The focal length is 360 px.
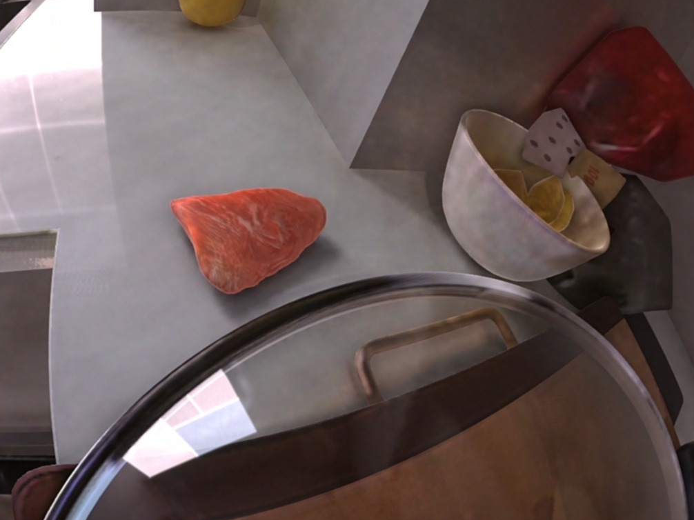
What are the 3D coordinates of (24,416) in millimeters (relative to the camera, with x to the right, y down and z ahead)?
(-579, 303, 433)

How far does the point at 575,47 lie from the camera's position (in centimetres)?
22.1

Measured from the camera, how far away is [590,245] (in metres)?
0.213

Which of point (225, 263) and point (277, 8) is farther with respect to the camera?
point (277, 8)

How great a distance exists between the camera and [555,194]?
0.789 ft

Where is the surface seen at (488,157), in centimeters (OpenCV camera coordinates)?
(11.5, -8.1, 27.0)

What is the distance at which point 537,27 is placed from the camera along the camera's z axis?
19.5 centimetres

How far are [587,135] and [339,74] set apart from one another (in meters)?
0.206

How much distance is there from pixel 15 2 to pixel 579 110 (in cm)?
70.1

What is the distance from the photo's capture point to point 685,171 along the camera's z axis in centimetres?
20.4

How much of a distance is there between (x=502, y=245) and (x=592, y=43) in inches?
8.35

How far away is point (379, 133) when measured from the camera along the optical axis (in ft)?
0.773

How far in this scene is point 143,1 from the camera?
0.314 meters

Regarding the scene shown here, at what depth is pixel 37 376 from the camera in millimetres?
320

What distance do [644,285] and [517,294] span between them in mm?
181

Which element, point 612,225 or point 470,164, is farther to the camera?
point 612,225

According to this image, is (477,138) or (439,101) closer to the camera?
(439,101)
